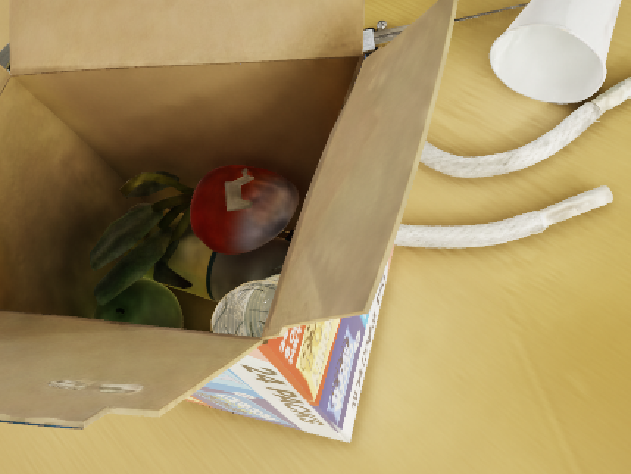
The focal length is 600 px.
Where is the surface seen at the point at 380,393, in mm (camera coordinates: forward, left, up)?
(474, -51, -124)

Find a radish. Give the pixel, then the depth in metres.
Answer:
[224,208], 0.418 metres

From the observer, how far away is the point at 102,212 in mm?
493

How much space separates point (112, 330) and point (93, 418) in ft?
0.295

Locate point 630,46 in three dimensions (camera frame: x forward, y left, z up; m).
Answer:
(0.558, -0.281, 0.170)

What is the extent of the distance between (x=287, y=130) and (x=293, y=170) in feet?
0.159

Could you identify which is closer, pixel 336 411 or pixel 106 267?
pixel 336 411

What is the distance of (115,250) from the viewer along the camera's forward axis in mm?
459

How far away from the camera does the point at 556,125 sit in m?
0.540

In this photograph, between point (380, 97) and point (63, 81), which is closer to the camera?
point (380, 97)

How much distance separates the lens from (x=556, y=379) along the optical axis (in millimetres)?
453

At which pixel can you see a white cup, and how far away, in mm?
[559,36], 576 mm

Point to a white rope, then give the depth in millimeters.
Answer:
(615, 93), 523 millimeters

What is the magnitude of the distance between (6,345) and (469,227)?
1.188 ft

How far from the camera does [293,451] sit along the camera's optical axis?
18.46 inches

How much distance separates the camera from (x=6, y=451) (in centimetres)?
51.9

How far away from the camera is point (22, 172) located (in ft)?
1.330

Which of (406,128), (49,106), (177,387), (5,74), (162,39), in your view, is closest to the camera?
(177,387)

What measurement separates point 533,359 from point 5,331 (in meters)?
0.368

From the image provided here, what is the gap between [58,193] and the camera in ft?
1.444
